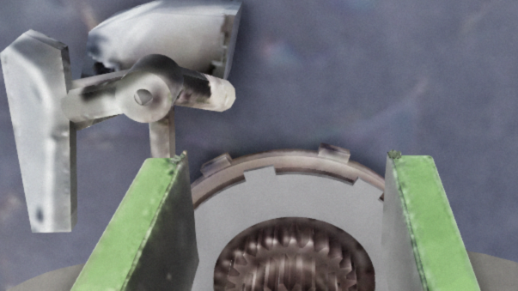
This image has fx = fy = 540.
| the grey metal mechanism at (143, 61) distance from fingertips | 5cm |
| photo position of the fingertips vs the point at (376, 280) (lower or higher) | Higher |
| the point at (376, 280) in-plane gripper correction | Right: 3cm / down: 9cm |
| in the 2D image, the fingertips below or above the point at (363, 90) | Below |
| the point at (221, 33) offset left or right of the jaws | Left: 2cm |
